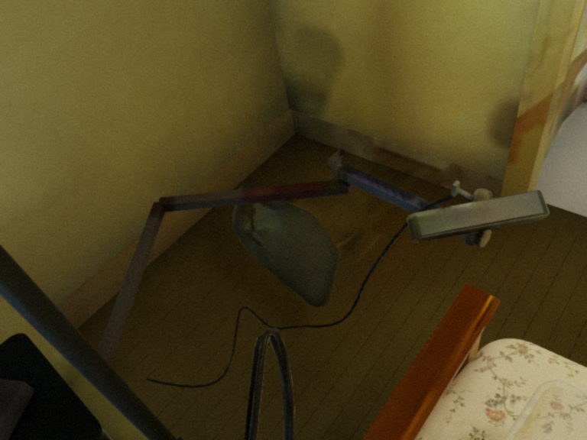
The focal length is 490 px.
Can you tell how far the spot at (546,213) is from the camera in meters? Format: JSON
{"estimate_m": 0.62}
Is the spot at (61,417) nearer the camera than the spot at (467,101), or is it the reverse? Format: JSON
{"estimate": "spot at (61,417)"}
What distance is there between the spot at (467,101) and the spot at (61,417) in meters? Format: JSON
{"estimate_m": 1.84}
In this picture, how far from the camera is the spot at (407,297) in meters? Format: JSON
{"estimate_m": 2.05}
Estimate depth: the spot at (434,84). In meters, please. Format: JSON
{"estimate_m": 2.10}
Say the depth of the spot at (497,237). In meters, please. Format: JSON
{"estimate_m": 2.19}
I'd like the distance from the camera to the spot at (136,386). In meters, please. Format: JSON
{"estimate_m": 1.97}
Find the real distance, not the image one, between the spot at (497,237) and the spot at (546,213). In meters, please. Format: JSON
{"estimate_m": 1.69}
